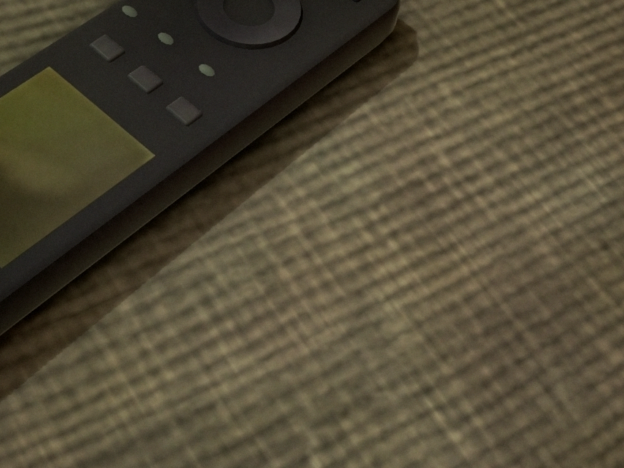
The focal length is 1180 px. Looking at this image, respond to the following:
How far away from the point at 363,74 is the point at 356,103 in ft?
0.04

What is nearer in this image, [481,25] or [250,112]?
[250,112]

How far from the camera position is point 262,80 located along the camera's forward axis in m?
0.30

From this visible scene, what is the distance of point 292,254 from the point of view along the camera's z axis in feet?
0.97

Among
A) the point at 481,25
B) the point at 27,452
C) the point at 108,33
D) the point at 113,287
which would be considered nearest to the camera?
the point at 27,452

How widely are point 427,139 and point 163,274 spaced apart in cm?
8.3

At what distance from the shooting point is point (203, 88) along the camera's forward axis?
0.985ft

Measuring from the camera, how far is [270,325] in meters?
0.28

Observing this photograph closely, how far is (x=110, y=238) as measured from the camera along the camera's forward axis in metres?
0.28

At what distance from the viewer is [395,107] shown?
326 millimetres

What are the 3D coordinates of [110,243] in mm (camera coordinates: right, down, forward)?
(-48, 2, 281)

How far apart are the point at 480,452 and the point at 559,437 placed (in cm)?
2.0

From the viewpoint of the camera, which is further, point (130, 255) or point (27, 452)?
point (130, 255)

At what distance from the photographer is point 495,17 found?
35.0 centimetres

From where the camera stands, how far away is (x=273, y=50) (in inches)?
12.23

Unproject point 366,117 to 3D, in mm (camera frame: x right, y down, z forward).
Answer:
(15, -32, 322)

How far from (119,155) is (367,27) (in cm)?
8.0

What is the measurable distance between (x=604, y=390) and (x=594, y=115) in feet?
0.28

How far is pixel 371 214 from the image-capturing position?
0.30 metres

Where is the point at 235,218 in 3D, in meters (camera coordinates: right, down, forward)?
(-0.019, -0.004, 0.299)

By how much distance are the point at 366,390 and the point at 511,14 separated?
0.441ft

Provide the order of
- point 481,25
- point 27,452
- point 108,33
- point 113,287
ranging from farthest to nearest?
point 481,25 → point 108,33 → point 113,287 → point 27,452

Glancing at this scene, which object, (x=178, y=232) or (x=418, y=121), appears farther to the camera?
(x=418, y=121)
